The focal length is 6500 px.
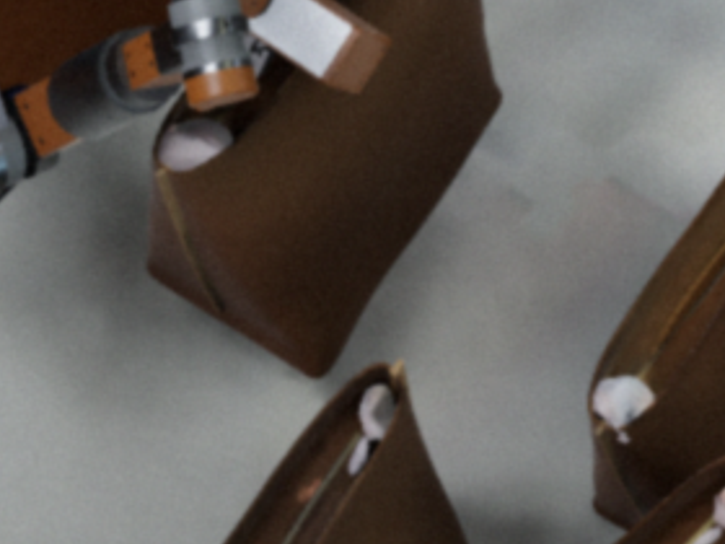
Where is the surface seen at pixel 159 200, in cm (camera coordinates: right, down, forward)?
(-14.0, -4.9, 449.0)

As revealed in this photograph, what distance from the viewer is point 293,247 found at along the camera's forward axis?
4536 mm

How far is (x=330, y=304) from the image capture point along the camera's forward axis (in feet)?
15.141

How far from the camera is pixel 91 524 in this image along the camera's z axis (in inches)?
185.68

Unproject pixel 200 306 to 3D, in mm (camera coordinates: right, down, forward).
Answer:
(-116, 25, 4671)

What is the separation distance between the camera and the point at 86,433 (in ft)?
15.565

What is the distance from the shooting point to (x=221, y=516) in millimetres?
4708

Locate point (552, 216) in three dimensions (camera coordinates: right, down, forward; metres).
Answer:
(0.140, -0.041, 4.775)

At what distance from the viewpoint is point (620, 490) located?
455.2 cm

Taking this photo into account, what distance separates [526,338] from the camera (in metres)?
4.739

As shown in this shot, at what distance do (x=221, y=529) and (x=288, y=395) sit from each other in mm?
114

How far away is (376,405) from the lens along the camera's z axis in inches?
173.49

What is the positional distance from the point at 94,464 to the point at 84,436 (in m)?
0.024

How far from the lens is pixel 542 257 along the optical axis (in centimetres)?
476.2

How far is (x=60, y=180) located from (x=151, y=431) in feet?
0.704

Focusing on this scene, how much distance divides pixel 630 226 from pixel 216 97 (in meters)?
0.670
